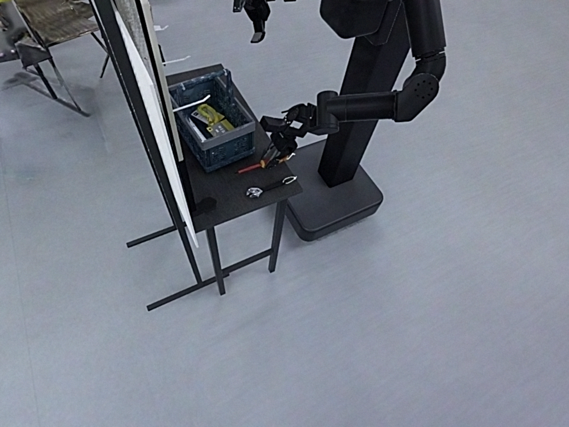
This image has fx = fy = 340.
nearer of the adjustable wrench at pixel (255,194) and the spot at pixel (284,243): The adjustable wrench at pixel (255,194)
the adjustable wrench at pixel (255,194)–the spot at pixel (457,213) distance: 5.5 ft
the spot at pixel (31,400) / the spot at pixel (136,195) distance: 3.7 ft
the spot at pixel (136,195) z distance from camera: 6.9 ft
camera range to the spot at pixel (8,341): 5.3 ft
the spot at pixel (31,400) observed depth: 4.9 ft
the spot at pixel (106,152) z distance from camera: 7.4 ft
